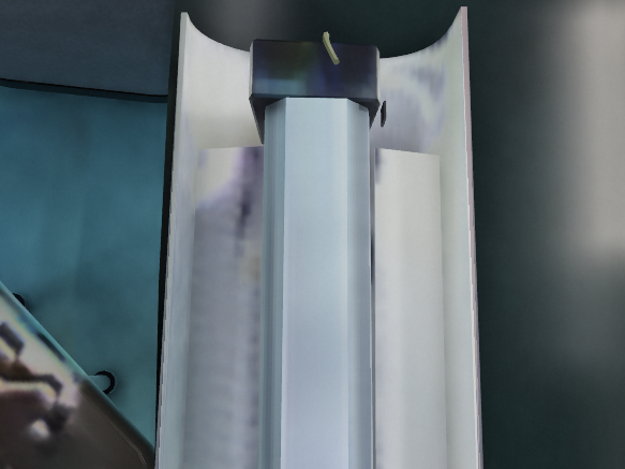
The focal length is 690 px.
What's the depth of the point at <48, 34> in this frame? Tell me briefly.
0.840 metres or so.
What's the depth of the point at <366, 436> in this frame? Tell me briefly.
0.202 metres or so.
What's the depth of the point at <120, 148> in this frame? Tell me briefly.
1.025 metres or so.
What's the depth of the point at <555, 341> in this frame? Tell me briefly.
0.276 metres or so.
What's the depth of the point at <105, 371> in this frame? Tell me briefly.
0.940 metres or so.
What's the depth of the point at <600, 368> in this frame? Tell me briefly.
0.277 metres or so.
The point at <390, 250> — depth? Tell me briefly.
The depth is 0.245 metres.
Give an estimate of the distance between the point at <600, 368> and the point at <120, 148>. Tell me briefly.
~0.866 metres
